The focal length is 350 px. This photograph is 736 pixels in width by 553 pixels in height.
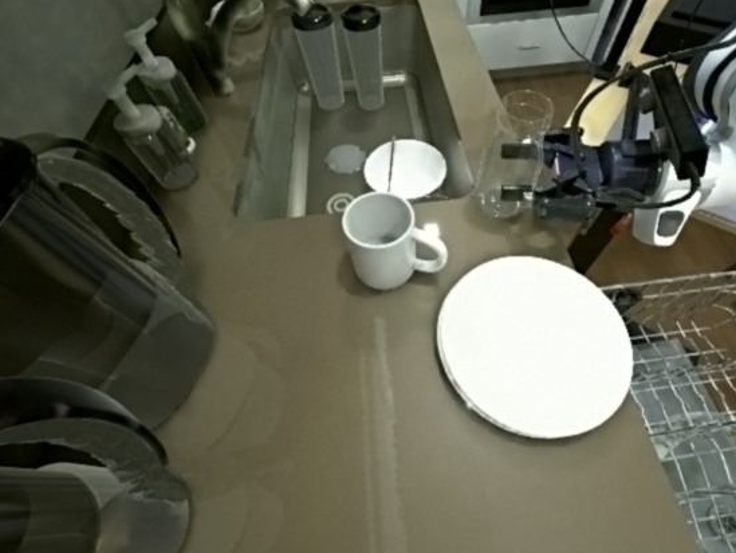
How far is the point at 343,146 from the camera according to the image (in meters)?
0.930

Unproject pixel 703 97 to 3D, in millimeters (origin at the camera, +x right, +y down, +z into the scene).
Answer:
(391, -209, 355)

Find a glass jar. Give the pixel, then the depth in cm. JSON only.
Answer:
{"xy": [520, 125], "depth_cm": 34.0}

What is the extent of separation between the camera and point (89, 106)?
525mm

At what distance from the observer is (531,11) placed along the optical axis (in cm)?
172.6

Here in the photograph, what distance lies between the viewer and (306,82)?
107.3cm

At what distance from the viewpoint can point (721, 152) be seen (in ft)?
1.076

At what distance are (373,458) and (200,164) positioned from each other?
537 millimetres

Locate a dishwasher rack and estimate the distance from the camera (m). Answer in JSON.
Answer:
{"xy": [672, 435], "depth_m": 0.604}

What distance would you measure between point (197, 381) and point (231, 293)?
0.112 m

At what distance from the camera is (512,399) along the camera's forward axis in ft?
1.172

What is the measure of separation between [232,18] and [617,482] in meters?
0.837

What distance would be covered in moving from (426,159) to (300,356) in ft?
1.787

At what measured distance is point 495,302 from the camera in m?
0.411

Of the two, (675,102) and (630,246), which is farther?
(630,246)

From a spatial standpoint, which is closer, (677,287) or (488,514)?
(488,514)

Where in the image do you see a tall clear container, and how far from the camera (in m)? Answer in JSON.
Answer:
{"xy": [329, 93], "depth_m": 0.970}

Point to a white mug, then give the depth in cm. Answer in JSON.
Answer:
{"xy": [385, 250], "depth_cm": 37.9}

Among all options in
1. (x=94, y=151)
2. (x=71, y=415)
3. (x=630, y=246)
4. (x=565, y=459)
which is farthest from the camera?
(x=630, y=246)

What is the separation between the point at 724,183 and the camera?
333mm

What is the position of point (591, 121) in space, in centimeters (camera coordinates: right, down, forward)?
(58.4, -40.4, 82.8)
